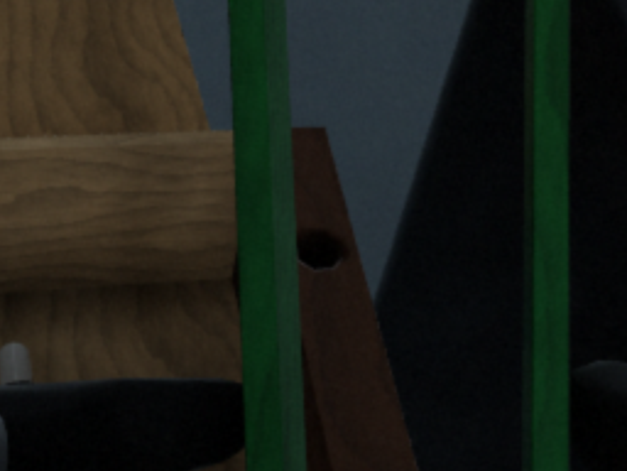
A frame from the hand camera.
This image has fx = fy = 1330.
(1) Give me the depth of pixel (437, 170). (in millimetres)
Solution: Around 385 millimetres
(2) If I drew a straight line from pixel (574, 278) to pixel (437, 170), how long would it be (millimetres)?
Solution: Around 88 millimetres
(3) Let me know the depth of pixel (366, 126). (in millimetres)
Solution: Around 1335 millimetres
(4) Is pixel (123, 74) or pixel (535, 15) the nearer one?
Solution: Pixel (535, 15)
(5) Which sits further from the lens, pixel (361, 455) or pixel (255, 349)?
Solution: Pixel (361, 455)
